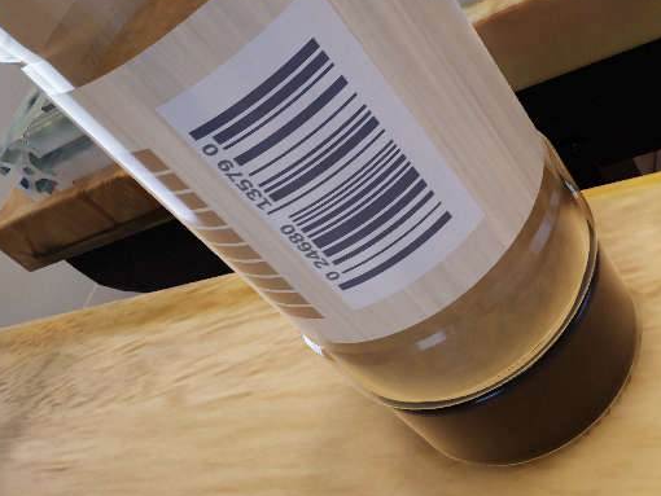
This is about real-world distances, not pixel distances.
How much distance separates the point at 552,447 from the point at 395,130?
0.060m

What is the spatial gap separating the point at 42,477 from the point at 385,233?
14.7 cm

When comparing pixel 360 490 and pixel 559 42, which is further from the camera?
pixel 559 42

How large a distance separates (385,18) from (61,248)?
1.503 feet

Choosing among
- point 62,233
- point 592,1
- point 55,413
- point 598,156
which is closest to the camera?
point 55,413

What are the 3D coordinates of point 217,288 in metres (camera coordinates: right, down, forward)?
(-0.028, 0.010, 0.212)

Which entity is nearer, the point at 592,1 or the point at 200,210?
the point at 200,210

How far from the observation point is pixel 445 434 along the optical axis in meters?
0.123

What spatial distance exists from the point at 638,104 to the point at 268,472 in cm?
26.2

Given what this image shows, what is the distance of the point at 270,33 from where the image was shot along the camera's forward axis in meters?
0.079

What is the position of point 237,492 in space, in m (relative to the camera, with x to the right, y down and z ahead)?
(-0.018, 0.047, 0.160)

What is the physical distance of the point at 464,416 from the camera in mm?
116

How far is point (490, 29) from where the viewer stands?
323 mm

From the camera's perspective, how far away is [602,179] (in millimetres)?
382

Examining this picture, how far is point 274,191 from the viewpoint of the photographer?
3.50 inches

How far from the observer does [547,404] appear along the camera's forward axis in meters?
0.116

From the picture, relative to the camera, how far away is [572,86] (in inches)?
13.96
